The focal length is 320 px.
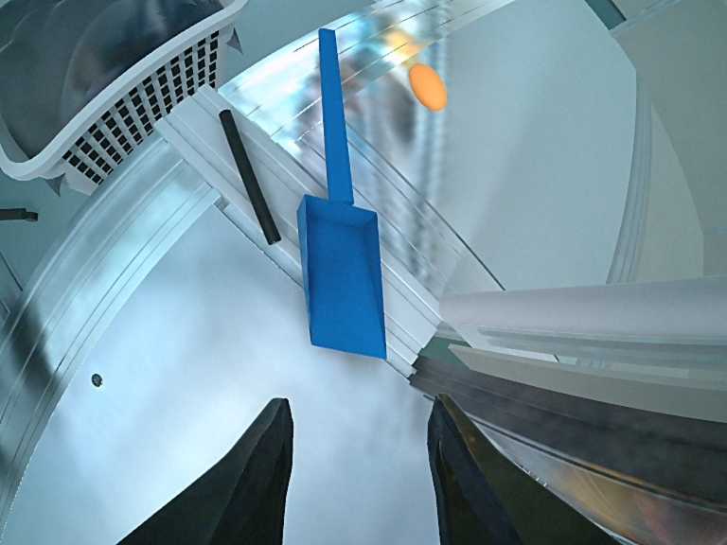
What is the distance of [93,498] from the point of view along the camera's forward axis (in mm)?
149

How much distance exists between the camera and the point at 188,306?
0.203m

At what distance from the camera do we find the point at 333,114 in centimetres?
22.8

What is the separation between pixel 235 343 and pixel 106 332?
0.104 meters

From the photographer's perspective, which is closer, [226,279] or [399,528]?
[226,279]

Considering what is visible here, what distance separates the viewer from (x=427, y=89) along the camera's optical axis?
0.870ft

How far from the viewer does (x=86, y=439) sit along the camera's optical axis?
0.158m

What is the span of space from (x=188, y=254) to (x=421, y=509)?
0.314 meters

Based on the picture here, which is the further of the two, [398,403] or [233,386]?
[398,403]

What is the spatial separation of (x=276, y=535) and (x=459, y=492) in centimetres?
5.6

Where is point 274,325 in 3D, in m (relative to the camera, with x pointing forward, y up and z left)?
(0.223, -0.039, 0.065)

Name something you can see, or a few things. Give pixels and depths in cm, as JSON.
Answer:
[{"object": "blue dustpan", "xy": [331, 304], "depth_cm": 22.9}, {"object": "black pen", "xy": [253, 183], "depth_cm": 21.7}]

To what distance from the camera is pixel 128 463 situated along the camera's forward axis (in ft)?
0.556

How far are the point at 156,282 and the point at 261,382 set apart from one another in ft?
0.352

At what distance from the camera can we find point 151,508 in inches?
6.66

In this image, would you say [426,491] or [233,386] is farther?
[426,491]

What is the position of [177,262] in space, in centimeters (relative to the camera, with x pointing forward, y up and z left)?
(20.2, 0.7, 13.5)

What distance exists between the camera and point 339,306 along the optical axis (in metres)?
0.231
